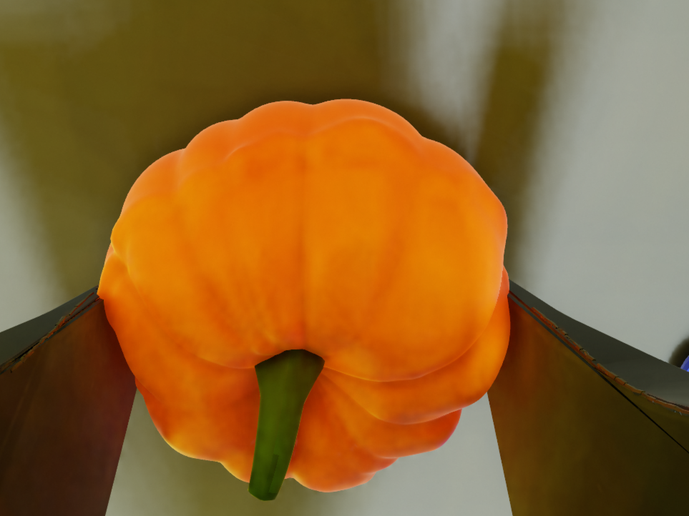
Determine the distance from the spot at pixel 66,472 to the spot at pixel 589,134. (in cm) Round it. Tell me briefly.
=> Roughly 13 cm in a straight line.
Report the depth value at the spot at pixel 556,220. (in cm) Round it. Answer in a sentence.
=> The camera is 16 cm from the spot at pixel 556,220.
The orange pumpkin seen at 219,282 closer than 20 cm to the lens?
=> Yes.
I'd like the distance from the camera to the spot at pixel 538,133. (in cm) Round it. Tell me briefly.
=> Somewhere near 15 cm.
